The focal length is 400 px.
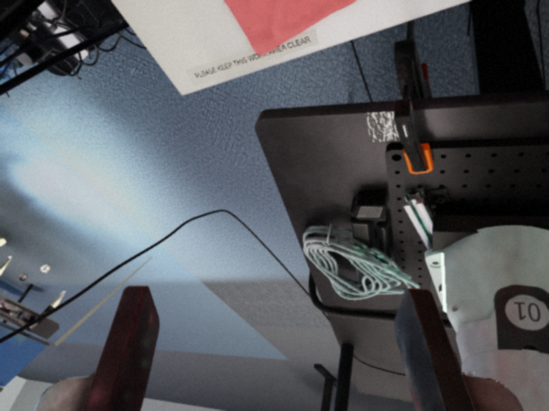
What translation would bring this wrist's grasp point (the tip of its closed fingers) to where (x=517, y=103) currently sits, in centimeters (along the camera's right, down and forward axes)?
(23.8, -12.6, 26.2)

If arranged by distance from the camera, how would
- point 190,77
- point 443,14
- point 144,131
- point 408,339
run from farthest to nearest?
point 144,131, point 443,14, point 190,77, point 408,339

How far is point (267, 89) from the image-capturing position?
141.3 cm

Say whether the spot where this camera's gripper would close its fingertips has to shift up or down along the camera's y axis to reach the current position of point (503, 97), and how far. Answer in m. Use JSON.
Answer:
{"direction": "up", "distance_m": 0.135}

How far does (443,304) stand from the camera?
477mm

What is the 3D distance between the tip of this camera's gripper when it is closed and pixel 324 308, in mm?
774

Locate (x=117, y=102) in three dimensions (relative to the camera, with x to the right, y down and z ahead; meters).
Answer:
(-0.641, -0.421, 1.628)

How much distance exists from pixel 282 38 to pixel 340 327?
28.13 inches

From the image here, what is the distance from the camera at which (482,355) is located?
0.405 meters

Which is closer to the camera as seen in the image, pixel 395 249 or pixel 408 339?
pixel 408 339

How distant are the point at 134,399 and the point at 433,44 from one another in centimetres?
127.6

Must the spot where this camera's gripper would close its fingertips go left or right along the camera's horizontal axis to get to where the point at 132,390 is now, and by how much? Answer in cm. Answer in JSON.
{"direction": "left", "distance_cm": 3.8}

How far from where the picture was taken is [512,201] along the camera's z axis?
48.1cm

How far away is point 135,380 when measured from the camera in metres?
0.105

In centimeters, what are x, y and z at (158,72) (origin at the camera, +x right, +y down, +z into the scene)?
(-42.5, -48.7, 146.0)

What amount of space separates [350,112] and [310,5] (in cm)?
11.9

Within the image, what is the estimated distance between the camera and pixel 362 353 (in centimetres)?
105.9

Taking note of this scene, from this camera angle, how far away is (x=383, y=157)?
19.37 inches

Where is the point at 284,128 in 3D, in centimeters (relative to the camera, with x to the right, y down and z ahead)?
(1.2, -9.5, 49.1)

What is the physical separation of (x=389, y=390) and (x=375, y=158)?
1.032 m

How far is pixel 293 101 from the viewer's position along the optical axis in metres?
1.429

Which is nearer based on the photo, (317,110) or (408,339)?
(408,339)

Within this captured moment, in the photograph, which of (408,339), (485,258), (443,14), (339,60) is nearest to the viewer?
(408,339)

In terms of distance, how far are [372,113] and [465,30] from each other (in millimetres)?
876

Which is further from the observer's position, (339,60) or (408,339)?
(339,60)

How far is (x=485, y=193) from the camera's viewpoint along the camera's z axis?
481mm

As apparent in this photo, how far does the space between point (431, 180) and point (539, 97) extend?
5.44 inches
